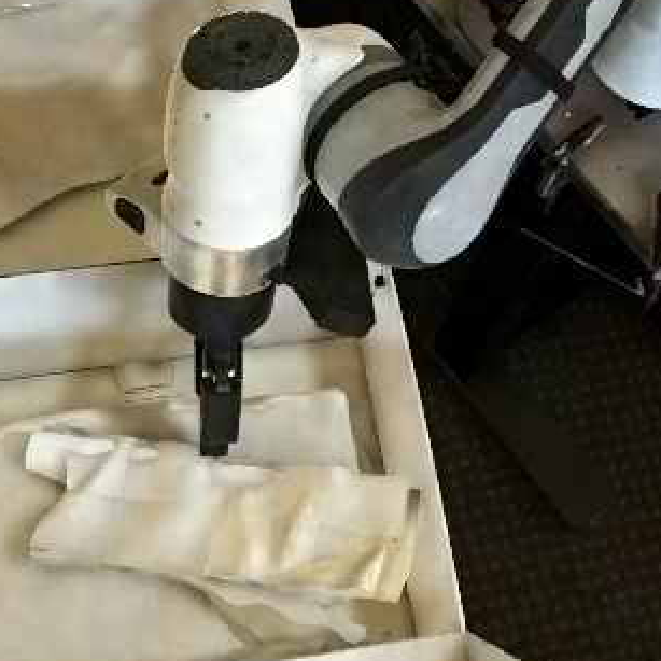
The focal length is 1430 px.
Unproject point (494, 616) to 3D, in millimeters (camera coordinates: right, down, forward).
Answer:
(245, 429, 2134)

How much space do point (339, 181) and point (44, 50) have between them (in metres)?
0.531

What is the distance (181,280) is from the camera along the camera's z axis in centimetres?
96.0

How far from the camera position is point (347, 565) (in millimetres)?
1048

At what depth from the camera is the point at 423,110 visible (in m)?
0.880

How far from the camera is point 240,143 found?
860 millimetres

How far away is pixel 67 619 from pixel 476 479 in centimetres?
122.2

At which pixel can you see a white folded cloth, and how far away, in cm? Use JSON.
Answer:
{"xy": [52, 37], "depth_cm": 132.7}

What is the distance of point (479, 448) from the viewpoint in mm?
2242

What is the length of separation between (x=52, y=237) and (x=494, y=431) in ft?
3.412

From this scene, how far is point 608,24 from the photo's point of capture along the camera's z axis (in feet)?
2.869

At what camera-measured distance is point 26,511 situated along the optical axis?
110.1cm

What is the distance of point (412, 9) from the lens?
2.572 m

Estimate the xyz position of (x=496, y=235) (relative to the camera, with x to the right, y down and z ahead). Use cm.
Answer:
(21.5, -12.2, 185.0)
